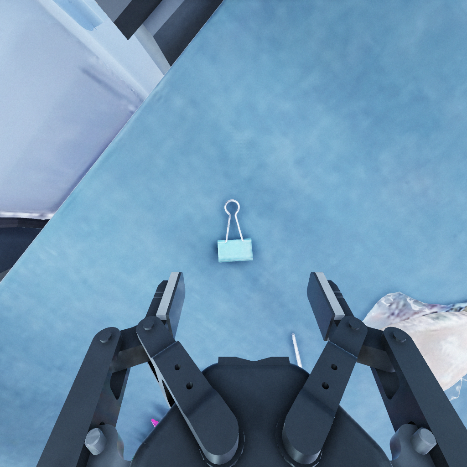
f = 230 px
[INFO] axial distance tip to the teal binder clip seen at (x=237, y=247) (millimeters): 46
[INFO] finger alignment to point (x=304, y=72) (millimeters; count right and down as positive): (45, -126)
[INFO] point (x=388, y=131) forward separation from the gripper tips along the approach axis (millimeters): 78
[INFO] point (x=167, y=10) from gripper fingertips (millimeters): 193
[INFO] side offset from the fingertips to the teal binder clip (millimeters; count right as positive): -5
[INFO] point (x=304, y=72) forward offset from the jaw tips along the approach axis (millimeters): 85
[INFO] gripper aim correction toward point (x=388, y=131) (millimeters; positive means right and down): (118, -85)
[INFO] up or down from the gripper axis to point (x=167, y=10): up
